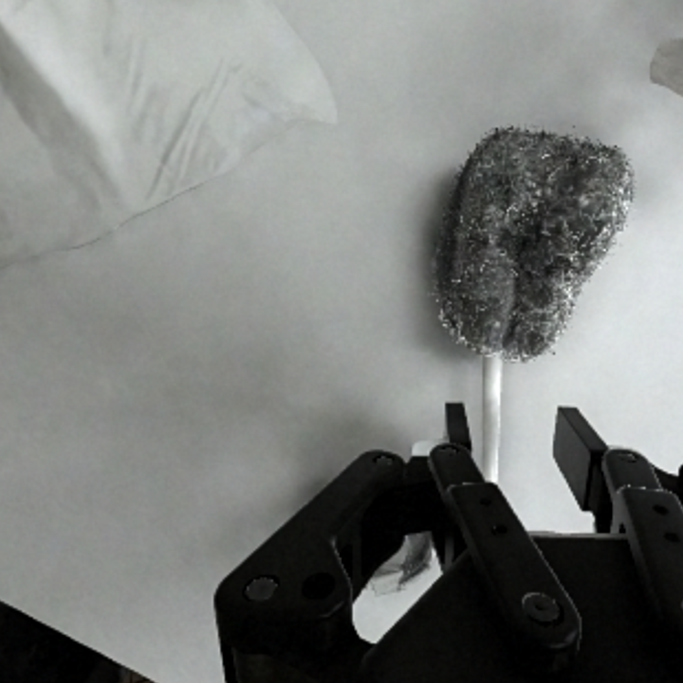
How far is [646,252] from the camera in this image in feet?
0.614

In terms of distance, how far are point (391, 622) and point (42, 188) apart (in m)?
0.332

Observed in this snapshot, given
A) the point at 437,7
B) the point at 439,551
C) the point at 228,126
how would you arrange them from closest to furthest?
the point at 439,551 < the point at 437,7 < the point at 228,126

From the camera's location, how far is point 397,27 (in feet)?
0.615

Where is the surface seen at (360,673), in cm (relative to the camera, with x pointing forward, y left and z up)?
(6.6, -0.5, -5.2)

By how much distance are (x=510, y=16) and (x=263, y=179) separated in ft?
0.427

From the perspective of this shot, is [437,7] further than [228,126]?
No

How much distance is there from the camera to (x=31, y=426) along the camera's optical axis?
0.302m

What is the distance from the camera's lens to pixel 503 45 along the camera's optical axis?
0.179m

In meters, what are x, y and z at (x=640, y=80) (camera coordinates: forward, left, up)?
(0.169, -0.134, 0.113)

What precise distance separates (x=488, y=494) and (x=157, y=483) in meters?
0.256

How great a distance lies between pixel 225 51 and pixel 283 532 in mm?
205

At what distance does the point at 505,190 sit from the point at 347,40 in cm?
10.5

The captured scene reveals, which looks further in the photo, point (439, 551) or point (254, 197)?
point (254, 197)

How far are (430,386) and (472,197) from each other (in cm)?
11.0

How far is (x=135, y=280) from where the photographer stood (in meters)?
0.254

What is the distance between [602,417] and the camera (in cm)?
21.7

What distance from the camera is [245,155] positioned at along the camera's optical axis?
0.720 ft

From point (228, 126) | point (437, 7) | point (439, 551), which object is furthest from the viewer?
point (228, 126)

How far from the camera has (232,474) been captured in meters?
0.283

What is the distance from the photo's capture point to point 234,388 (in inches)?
10.34

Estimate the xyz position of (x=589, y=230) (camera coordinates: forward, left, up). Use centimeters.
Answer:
(13.8, -9.0, 3.9)
